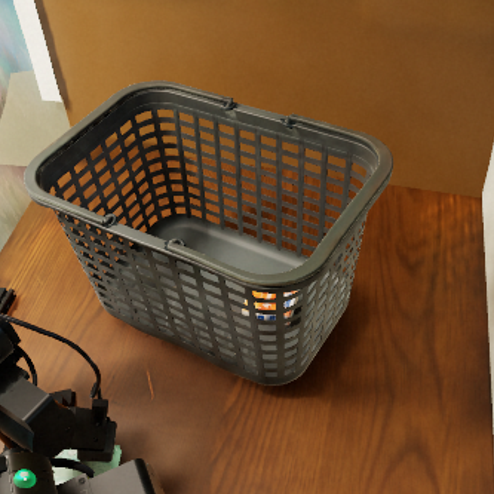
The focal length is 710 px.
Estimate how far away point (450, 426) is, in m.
0.93
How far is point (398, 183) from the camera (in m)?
1.28
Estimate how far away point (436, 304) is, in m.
1.08
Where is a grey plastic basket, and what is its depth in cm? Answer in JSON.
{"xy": [155, 275], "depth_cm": 90.6}
